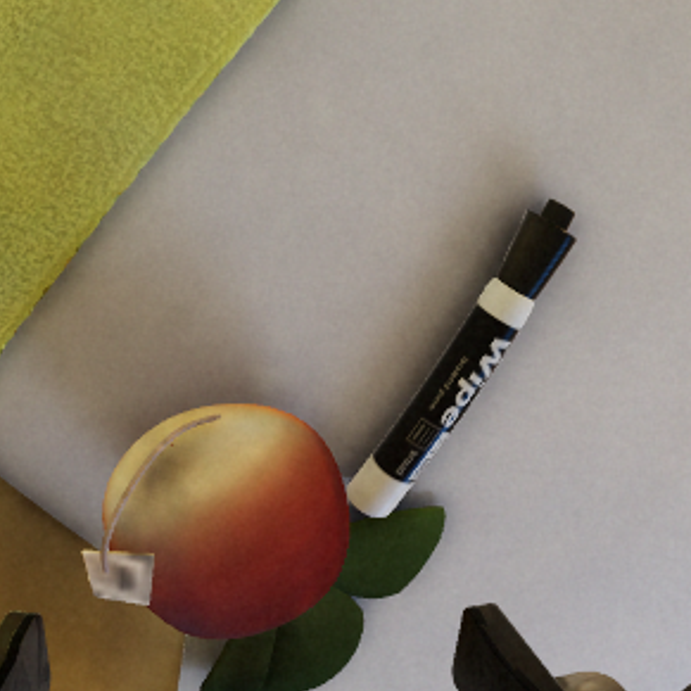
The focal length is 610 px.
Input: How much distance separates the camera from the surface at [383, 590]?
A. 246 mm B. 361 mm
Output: A. 246 mm
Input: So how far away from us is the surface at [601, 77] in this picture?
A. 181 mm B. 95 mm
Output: A. 181 mm
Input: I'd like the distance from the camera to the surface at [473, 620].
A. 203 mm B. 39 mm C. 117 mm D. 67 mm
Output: C. 117 mm
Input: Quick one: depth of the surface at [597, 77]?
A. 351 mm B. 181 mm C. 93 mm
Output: B. 181 mm
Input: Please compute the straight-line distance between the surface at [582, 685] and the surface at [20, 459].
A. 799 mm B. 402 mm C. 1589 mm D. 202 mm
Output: D. 202 mm
